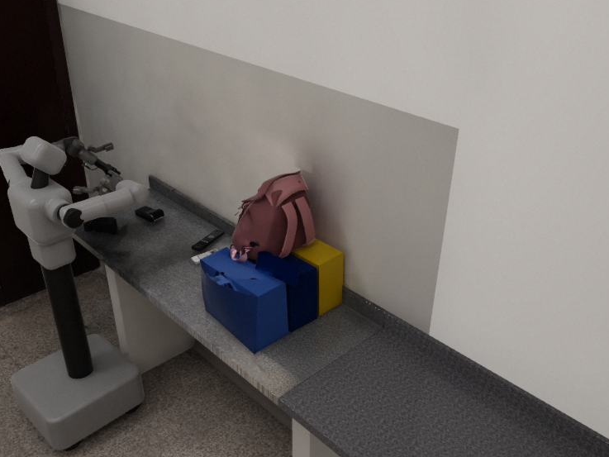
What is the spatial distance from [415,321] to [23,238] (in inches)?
112.17

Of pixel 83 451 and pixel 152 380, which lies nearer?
pixel 83 451

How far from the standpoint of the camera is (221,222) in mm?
3166

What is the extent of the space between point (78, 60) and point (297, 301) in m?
2.325

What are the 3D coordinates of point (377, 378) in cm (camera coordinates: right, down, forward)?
(26.3, 54.3, 226.9)

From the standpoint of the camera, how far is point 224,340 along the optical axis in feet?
8.043

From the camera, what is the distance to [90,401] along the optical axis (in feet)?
10.134

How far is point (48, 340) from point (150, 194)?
46.97 inches

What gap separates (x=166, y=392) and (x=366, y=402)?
1690mm

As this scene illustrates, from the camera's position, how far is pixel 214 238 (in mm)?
3084

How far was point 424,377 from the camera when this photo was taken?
227.8 cm

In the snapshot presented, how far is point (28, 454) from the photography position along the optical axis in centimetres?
310.7

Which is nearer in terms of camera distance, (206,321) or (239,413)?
(206,321)

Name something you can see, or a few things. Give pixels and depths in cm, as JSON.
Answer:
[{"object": "black rounded block", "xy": [144, 211], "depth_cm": 329.0}, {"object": "blue file box", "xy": [265, 320], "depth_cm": 235.1}, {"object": "pink bag", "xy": [272, 217], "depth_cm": 237.3}]

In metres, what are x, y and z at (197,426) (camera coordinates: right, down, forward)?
(-0.563, 1.039, 3.289)

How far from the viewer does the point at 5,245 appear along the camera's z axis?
13.246 feet

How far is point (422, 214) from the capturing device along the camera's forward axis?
2198mm

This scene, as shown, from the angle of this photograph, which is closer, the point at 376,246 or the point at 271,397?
the point at 271,397
